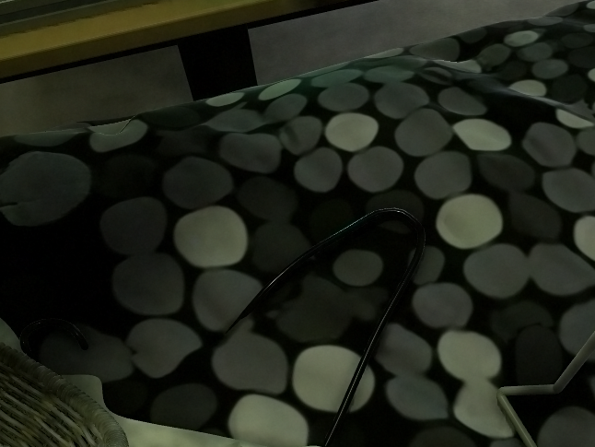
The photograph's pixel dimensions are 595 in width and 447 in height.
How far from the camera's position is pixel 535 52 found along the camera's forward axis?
2.190 ft

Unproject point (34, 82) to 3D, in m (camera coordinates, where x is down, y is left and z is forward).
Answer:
(-0.330, 0.615, 1.754)

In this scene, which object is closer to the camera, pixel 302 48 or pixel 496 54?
pixel 496 54

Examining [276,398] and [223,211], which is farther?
[223,211]

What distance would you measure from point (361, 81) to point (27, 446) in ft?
1.277

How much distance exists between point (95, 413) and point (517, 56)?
18.31 inches

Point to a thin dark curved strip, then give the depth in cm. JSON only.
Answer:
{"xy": [350, 390], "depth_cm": 49.3}

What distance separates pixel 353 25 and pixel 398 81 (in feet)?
3.887

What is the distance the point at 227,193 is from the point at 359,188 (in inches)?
4.02

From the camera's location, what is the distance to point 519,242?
1.732ft

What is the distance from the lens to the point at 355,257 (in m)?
0.550

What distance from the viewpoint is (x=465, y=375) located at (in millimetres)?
500

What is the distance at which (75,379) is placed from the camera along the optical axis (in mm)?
504

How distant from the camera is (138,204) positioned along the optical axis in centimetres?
57.8

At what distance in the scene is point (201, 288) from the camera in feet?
1.787

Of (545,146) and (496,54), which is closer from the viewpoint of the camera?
(545,146)

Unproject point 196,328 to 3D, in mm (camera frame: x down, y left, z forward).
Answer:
(76, 73, 539)

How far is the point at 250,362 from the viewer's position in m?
0.514
